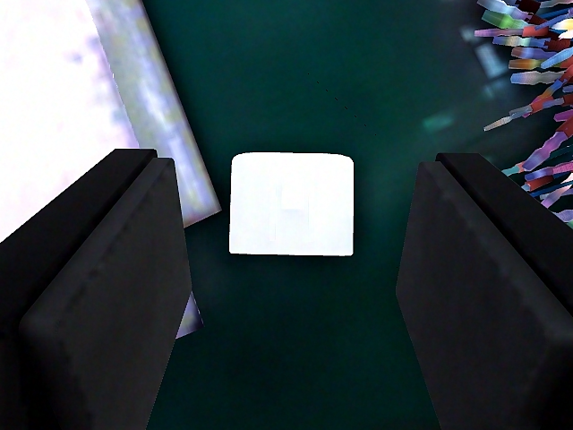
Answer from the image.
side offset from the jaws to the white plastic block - Right by 0.3 cm.
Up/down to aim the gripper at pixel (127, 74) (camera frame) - Up.
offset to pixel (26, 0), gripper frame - Left by 6.3 cm, up by 3.4 cm and forward by 4.7 cm.
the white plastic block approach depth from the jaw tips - 2.1 cm.
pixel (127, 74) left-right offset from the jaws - Left by 4.2 cm.
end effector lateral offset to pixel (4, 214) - Left by 6.5 cm.
